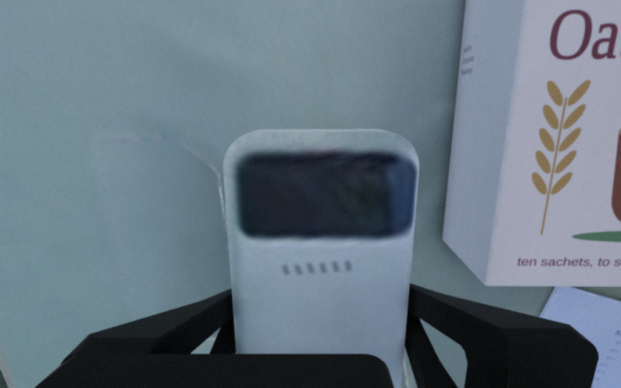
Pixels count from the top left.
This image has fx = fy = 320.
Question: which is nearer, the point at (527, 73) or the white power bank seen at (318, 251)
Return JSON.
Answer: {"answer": "white power bank seen at (318, 251)"}

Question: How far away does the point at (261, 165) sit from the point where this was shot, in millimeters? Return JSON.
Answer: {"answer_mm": 111}

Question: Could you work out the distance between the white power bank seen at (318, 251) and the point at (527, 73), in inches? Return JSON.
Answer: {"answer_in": 5.1}

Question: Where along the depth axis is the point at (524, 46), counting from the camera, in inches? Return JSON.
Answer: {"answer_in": 5.9}

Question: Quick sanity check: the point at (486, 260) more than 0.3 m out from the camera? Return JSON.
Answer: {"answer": false}

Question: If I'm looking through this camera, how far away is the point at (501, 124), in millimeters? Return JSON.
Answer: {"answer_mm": 163}

